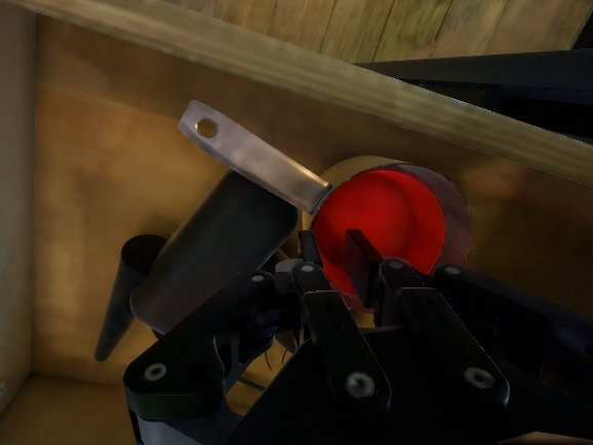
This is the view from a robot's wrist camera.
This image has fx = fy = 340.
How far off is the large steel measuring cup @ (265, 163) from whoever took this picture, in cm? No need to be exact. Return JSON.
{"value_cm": 16}
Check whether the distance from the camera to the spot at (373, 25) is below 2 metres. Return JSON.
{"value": true}
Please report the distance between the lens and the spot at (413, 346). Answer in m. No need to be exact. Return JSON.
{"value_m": 0.09}
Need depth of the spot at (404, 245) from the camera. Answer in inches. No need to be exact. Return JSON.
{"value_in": 9}
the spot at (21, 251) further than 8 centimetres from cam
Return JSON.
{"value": true}
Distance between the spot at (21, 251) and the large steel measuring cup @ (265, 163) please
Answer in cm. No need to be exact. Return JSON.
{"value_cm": 16}
